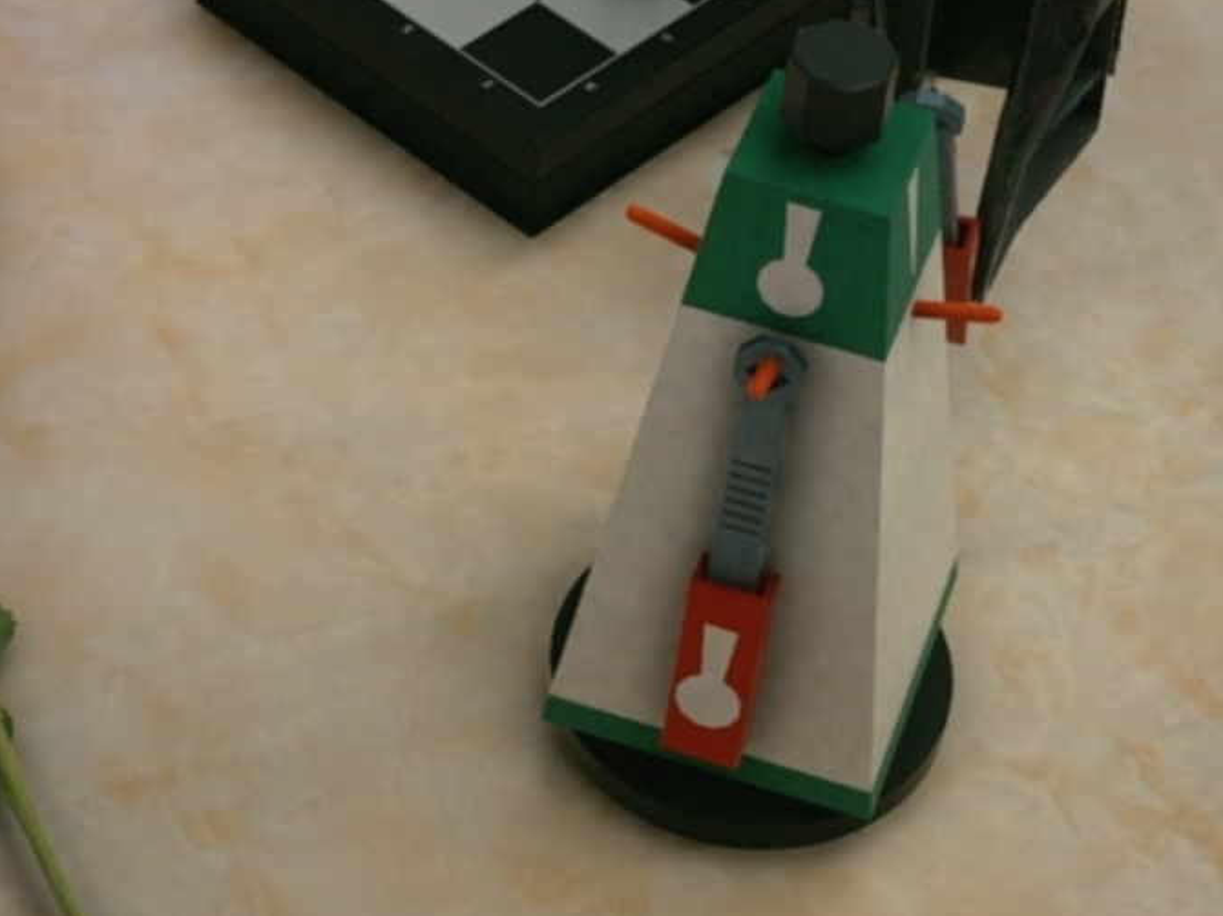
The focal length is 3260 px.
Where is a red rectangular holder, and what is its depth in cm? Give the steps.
Pixel: (709, 707)
Edge pixels: (677, 652), (762, 669)
Span in pixels = √((762 - 677)² + (669 - 652)²) = 87 px
Actual span ≈ 2.2 cm
Depth = focal length · actual span / span in pixels = 3260 · 2.2 / 87 = 82.4 cm
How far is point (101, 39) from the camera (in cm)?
107.5
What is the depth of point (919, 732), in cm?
88.7
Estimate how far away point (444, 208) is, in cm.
103.4
